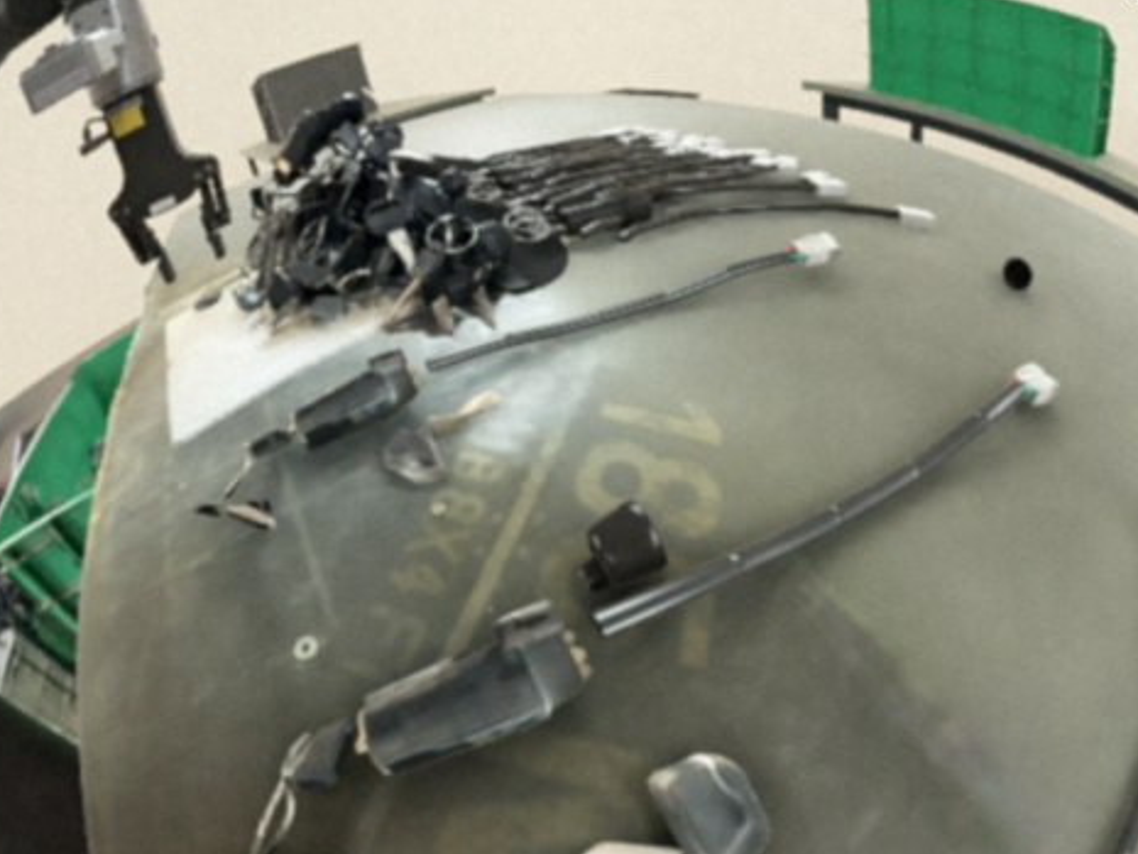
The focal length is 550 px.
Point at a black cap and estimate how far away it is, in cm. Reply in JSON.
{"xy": [613, 549], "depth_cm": 12.4}
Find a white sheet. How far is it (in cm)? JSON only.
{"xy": [204, 341], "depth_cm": 31.8}
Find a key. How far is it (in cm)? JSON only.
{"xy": [708, 786], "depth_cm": 9.1}
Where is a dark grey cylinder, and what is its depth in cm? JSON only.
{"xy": [449, 691], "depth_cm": 10.5}
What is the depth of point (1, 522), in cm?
58.9
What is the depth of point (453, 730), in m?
0.102
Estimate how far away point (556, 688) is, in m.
0.106
